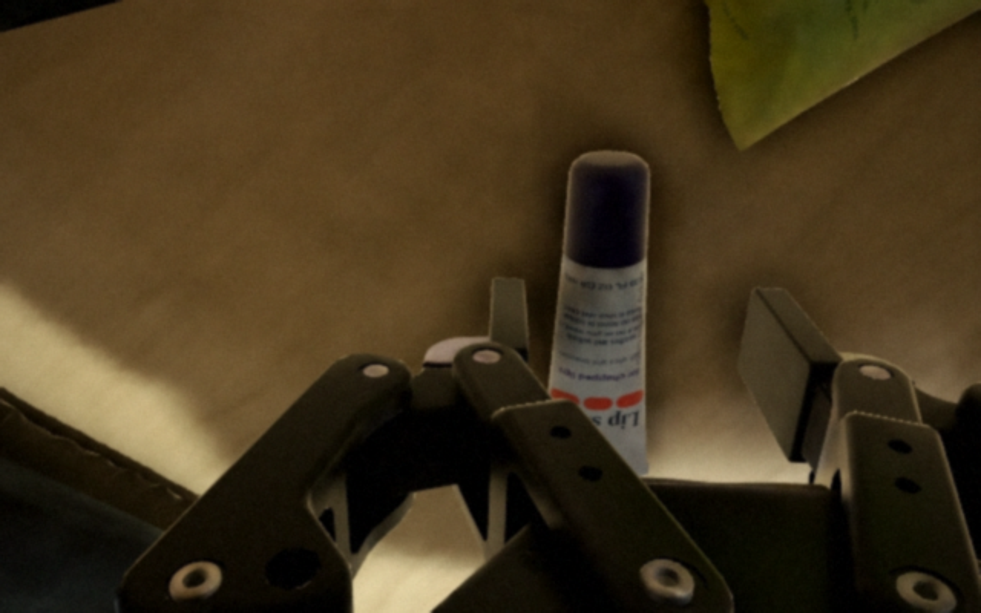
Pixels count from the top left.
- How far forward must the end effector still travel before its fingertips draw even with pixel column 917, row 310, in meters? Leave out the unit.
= 0.005
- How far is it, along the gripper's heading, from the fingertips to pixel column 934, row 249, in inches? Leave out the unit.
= 0.2
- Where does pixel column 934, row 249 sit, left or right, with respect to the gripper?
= right
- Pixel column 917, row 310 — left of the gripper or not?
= No
